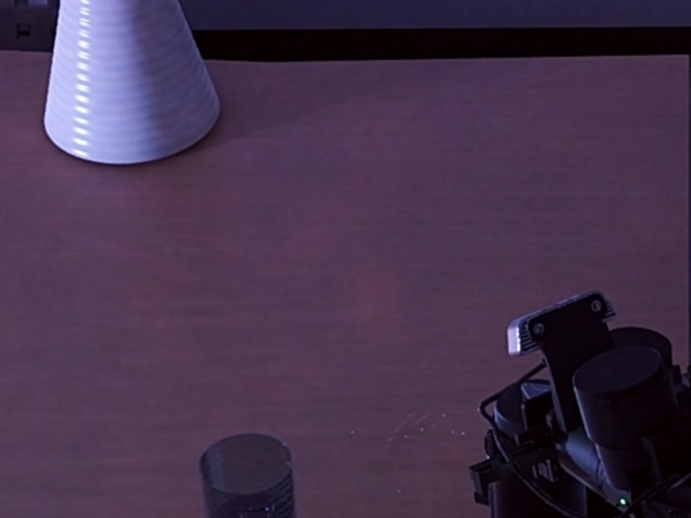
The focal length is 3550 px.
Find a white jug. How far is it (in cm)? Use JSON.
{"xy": [151, 77], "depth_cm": 324.1}
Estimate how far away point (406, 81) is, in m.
3.365
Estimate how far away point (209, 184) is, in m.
3.245
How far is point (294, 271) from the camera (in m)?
3.138
